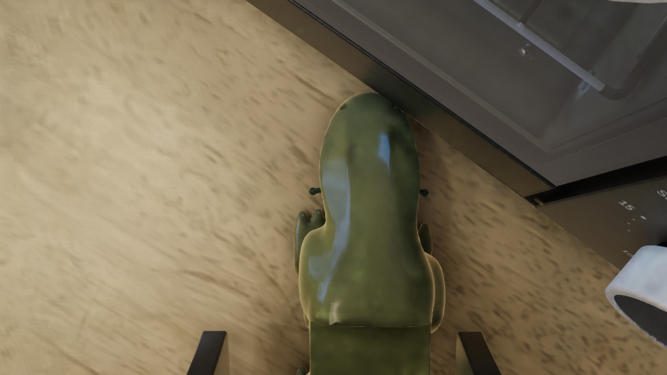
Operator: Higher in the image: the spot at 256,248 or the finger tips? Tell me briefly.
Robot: The spot at 256,248 is higher in the image.
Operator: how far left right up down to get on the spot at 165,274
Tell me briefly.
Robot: Just 6.1 centimeters to the left and 1.4 centimeters up.
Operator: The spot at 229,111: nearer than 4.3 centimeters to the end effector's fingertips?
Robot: nope
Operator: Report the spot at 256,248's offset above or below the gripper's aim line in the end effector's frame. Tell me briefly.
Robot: A correction of 2.2 centimeters up.
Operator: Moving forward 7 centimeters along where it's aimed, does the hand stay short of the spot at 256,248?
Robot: nope
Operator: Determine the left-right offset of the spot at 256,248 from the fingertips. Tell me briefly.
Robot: Close to 2.9 centimeters to the left.
